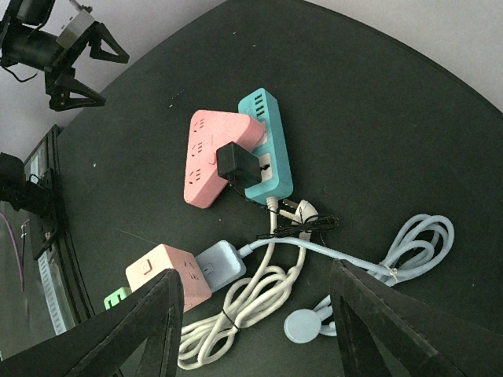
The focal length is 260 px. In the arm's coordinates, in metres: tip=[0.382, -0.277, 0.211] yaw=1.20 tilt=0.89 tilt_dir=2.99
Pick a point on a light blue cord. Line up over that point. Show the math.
Light blue cord: at (324, 250)
Going straight down, the gripper lands at: (301, 288)
Error right in the picture ≈ 0.029 m
Error up in the picture ≈ 0.035 m
Picture right, in the arm's axes = (cos(yaw), sin(yaw)) = (cos(1.20), sin(1.20)) = (0.362, 0.932)
Picture up, in the arm's axes = (-sin(yaw), cos(yaw)) = (-0.932, 0.362)
Move = error right × picture right + error up × picture up = 0.029 × (0.362, 0.932) + 0.035 × (-0.932, 0.362) = (-0.022, 0.040) m
New position = tip + move = (0.382, -0.277) + (-0.022, 0.040) = (0.360, -0.237) m
Distance to move = √((-0.022)² + 0.040²) = 0.046 m
Lined up already (within 0.02 m)? 0.046 ≥ 0.02, so no
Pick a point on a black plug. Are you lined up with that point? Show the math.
Black plug: at (230, 170)
Going straight down, the gripper lands at: (301, 288)
Error right in the picture ≈ -0.052 m
Error up in the picture ≈ 0.118 m
Picture right, in the arm's axes = (cos(yaw), sin(yaw)) = (cos(1.20), sin(1.20)) = (0.362, 0.932)
Picture up, in the arm's axes = (-sin(yaw), cos(yaw)) = (-0.932, 0.362)
Move = error right × picture right + error up × picture up = -0.052 × (0.362, 0.932) + 0.118 × (-0.932, 0.362) = (-0.129, -0.006) m
New position = tip + move = (0.382, -0.277) + (-0.129, -0.006) = (0.253, -0.283) m
Distance to move = √((-0.129)² + (-0.006)²) = 0.129 m
Lined up (within 0.02 m)? 0.129 ≥ 0.02, so no
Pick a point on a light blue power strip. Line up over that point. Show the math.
Light blue power strip: at (229, 263)
Going straight down, the gripper lands at: (301, 288)
Error right in the picture ≈ -0.075 m
Error up in the picture ≈ 0.033 m
Picture right, in the arm's axes = (cos(yaw), sin(yaw)) = (cos(1.20), sin(1.20)) = (0.362, 0.932)
Picture up, in the arm's axes = (-sin(yaw), cos(yaw)) = (-0.932, 0.362)
Move = error right × picture right + error up × picture up = -0.075 × (0.362, 0.932) + 0.033 × (-0.932, 0.362) = (-0.058, -0.058) m
New position = tip + move = (0.382, -0.277) + (-0.058, -0.058) = (0.324, -0.335) m
Distance to move = √((-0.058)² + (-0.058)²) = 0.082 m
Lined up already (within 0.02 m)? 0.082 ≥ 0.02, so no
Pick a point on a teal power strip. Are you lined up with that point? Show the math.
Teal power strip: at (260, 111)
Going straight down, the gripper lands at: (301, 288)
Error right in the picture ≈ -0.024 m
Error up in the picture ≈ 0.222 m
Picture right, in the arm's axes = (cos(yaw), sin(yaw)) = (cos(1.20), sin(1.20)) = (0.362, 0.932)
Picture up, in the arm's axes = (-sin(yaw), cos(yaw)) = (-0.932, 0.362)
Move = error right × picture right + error up × picture up = -0.024 × (0.362, 0.932) + 0.222 × (-0.932, 0.362) = (-0.216, 0.058) m
New position = tip + move = (0.382, -0.277) + (-0.216, 0.058) = (0.166, -0.219) m
Distance to move = √((-0.216)² + 0.058²) = 0.224 m
Lined up (within 0.02 m)? 0.224 ≥ 0.02, so no
